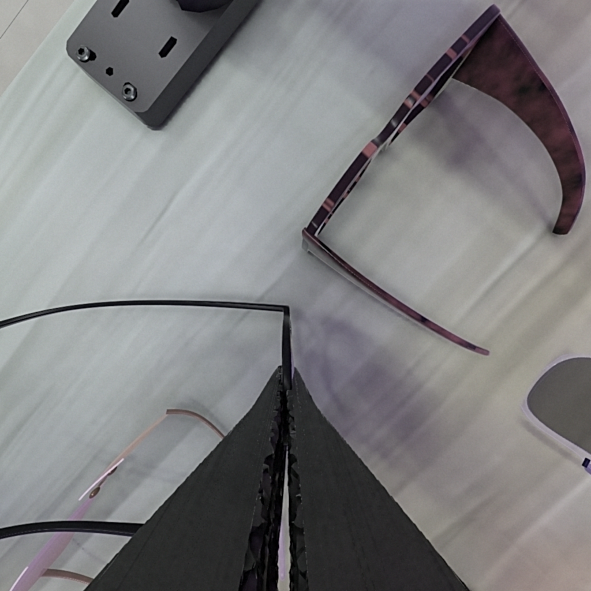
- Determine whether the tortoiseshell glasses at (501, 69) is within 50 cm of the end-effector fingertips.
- yes
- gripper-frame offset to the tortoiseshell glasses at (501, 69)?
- 11.6 cm right / 14.8 cm up / 6.1 cm forward
